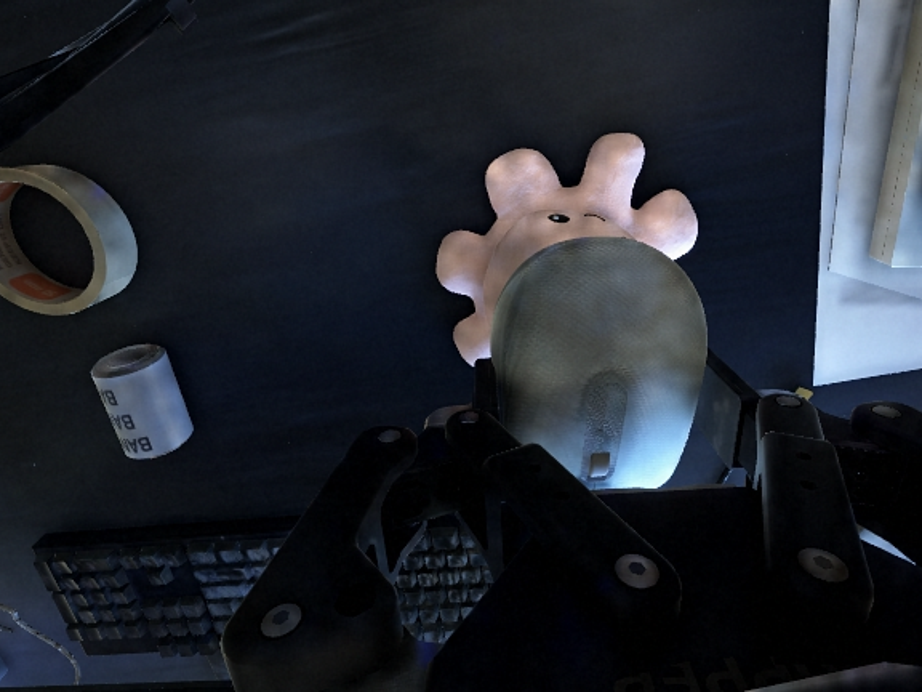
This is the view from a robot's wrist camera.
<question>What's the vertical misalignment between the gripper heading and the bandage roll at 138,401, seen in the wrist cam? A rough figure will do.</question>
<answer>Down: 0.10 meters</answer>
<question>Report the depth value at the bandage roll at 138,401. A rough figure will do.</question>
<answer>About 0.35 meters</answer>
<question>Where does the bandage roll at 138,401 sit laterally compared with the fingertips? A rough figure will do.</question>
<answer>Left: 0.28 meters</answer>
